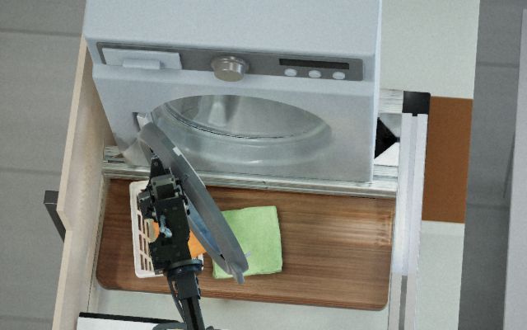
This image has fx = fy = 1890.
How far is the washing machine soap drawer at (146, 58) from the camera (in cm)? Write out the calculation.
True size ≈ 10.1 cm
Edge pixels: (104, 56), (181, 61)
Size in pixels = √((181 - 104)² + (61 - 56)²) = 77 px
Distance = focal length · true size / size in pixels = 1890 · 10.1 / 77 = 247.9 cm
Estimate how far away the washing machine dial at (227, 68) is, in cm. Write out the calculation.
True size ≈ 4.6 cm
Edge pixels: (213, 68), (248, 68)
Size in pixels = 248 - 213 = 35 px
Distance = focal length · true size / size in pixels = 1890 · 4.6 / 35 = 248.4 cm
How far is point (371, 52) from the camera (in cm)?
239.7
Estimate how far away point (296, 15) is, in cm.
242.0
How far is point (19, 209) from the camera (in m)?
3.78
